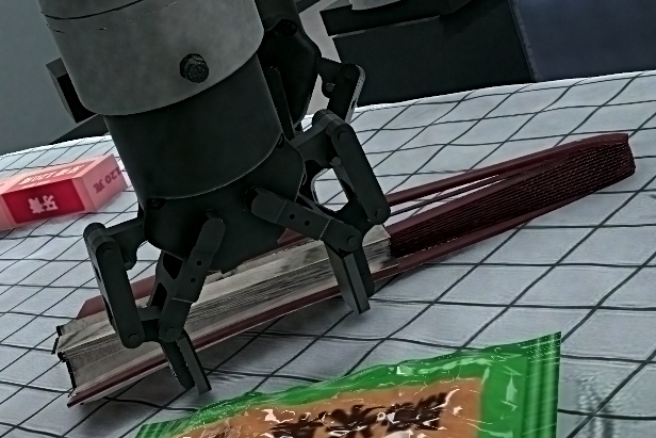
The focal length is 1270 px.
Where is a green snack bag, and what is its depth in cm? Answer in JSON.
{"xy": [499, 401], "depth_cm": 48.9}
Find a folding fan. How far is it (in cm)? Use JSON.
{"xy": [461, 216], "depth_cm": 68.0}
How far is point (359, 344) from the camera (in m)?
0.632
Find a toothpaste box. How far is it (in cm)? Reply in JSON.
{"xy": [69, 183], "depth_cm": 107.0}
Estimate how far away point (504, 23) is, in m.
1.247
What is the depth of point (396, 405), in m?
0.504
